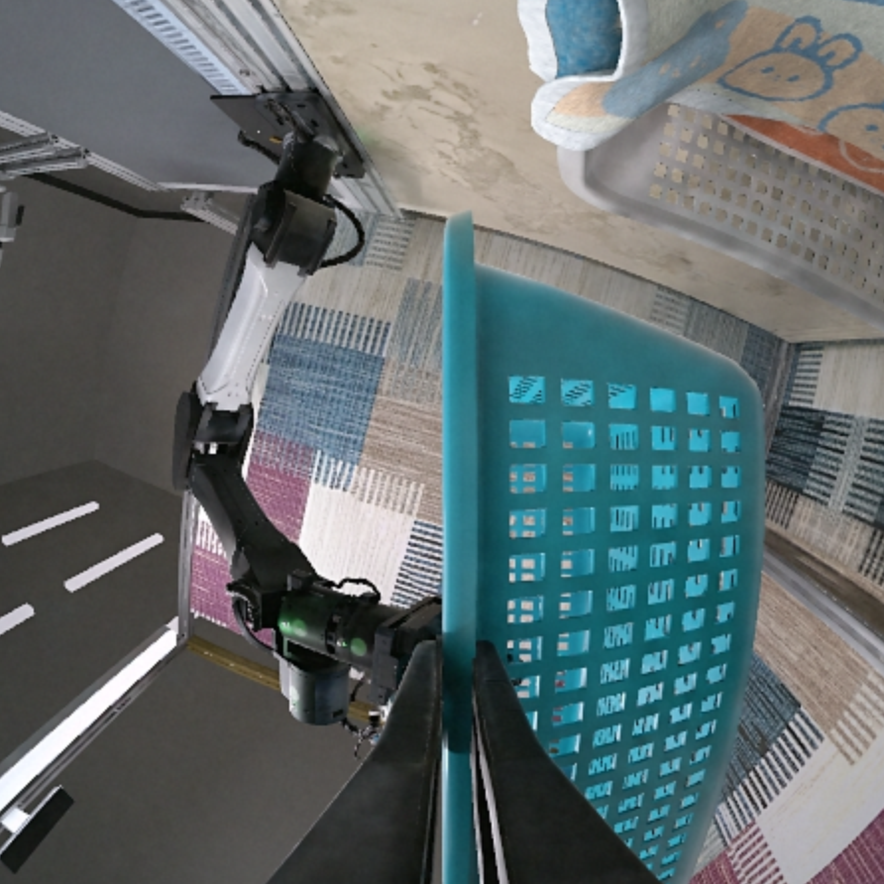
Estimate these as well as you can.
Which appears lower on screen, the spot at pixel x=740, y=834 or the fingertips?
The spot at pixel x=740, y=834.
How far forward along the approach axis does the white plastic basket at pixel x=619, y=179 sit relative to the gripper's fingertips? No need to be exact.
About 21 cm.
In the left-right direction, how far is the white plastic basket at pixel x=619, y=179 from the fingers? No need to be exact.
9 cm right.
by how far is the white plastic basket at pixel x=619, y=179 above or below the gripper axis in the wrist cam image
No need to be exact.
12 cm up.
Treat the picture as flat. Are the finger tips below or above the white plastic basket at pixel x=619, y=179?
Below.
